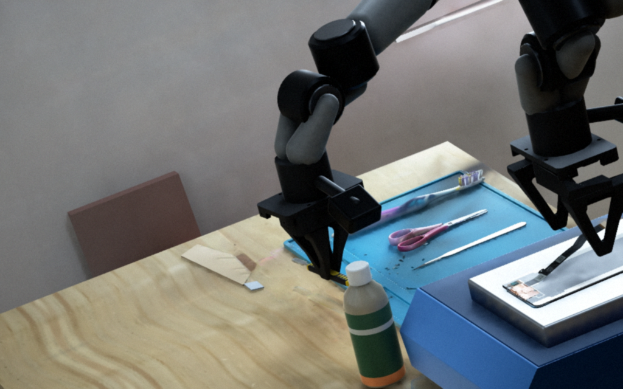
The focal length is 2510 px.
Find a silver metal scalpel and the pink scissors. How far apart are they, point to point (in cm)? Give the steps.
Silver metal scalpel: at (481, 240), depth ~ 280.4 cm
Pink scissors: at (412, 237), depth ~ 285.3 cm
Offset in the image plane ~ 7.5 cm
Depth offset = 285.3 - 280.4 = 4.9 cm
Total distance = sqrt(offset in the image plane**2 + depth offset**2) = sqrt(7.5**2 + 4.9**2) = 9.0 cm
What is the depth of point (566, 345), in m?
2.329
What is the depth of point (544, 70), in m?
2.281
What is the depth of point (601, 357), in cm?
232.5
